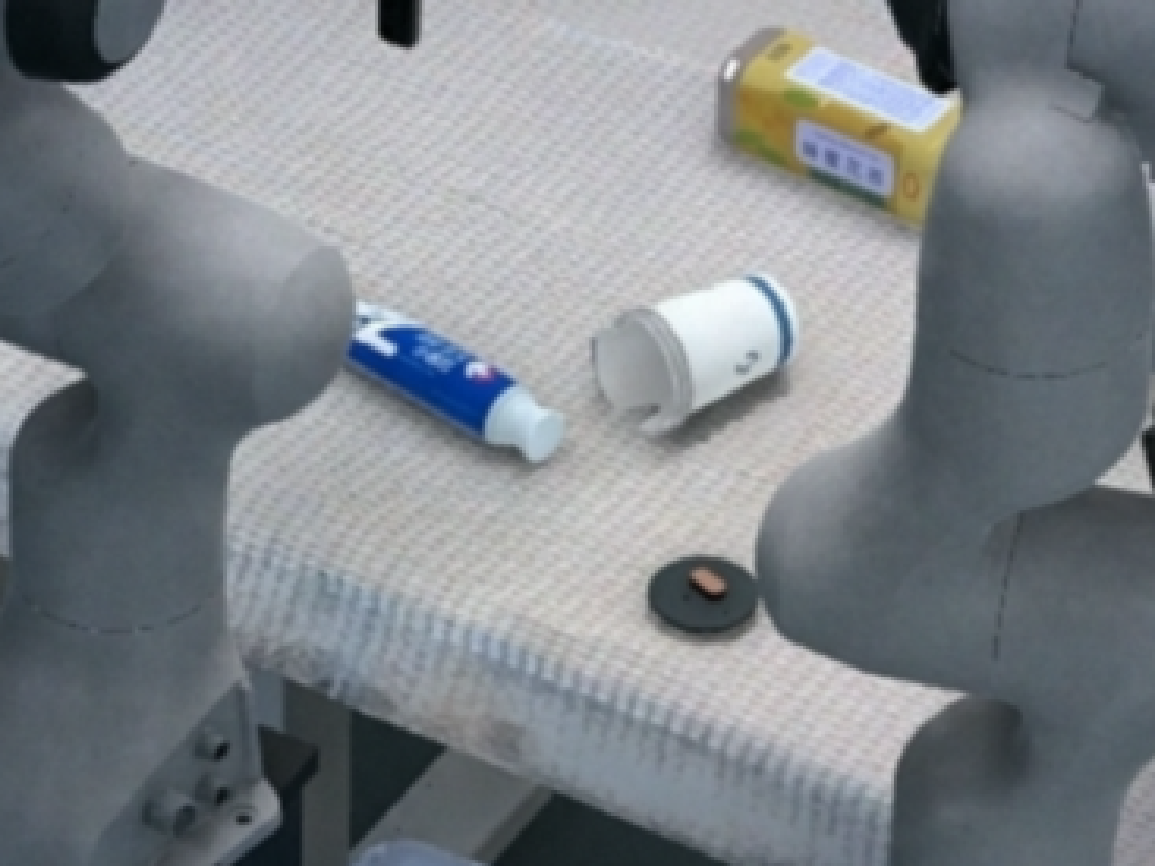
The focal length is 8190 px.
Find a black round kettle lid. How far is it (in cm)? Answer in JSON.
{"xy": [693, 609], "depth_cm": 439.6}
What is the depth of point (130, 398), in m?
4.043
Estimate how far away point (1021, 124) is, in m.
3.694
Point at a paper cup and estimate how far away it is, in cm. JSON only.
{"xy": [634, 366], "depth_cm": 455.6}
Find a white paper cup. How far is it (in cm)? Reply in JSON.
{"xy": [728, 322], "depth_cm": 451.7}
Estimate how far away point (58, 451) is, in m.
4.112
